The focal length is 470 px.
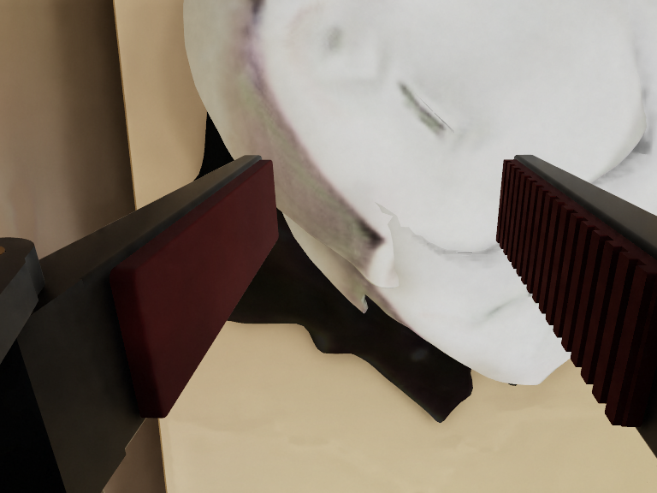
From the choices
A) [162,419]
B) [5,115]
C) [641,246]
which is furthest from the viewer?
[5,115]

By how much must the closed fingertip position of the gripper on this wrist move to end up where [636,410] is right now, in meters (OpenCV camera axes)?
(0.022, 0.033, -0.068)

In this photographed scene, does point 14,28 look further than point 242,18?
Yes

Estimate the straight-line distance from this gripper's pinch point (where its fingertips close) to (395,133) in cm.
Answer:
7.2

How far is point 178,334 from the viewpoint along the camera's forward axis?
6.7 centimetres

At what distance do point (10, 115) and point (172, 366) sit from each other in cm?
41.5

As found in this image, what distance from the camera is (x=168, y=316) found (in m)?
0.063

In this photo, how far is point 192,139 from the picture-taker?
12.22 inches

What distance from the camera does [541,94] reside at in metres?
0.182

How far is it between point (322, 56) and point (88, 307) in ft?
0.476

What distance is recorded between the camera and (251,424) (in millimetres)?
326

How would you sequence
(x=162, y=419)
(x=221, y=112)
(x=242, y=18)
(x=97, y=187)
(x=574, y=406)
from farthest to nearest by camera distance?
(x=97, y=187)
(x=162, y=419)
(x=574, y=406)
(x=221, y=112)
(x=242, y=18)

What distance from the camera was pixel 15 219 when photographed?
0.390 m

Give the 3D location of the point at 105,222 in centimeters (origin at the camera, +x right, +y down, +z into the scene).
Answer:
(-22.9, -2.4, 50.6)

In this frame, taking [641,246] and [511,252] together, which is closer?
[641,246]

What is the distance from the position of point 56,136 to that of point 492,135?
404 millimetres

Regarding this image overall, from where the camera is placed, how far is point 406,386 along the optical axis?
1.003 feet

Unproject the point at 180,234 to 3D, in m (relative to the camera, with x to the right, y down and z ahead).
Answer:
(-0.020, -0.002, 0.067)

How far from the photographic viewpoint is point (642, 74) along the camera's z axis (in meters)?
0.185

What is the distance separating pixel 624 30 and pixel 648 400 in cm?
18.8

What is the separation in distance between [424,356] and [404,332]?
28 mm

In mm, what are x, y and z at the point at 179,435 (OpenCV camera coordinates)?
(-102, 130, 333)

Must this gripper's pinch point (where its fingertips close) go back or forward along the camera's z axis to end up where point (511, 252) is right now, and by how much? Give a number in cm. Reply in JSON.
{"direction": "back", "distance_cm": 1.7}

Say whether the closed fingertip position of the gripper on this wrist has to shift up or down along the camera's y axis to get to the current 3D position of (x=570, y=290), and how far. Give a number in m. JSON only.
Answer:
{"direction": "down", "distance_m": 0.020}

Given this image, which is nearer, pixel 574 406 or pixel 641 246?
pixel 641 246

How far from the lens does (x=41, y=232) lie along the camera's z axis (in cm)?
41.6

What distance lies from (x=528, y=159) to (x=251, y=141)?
128 millimetres
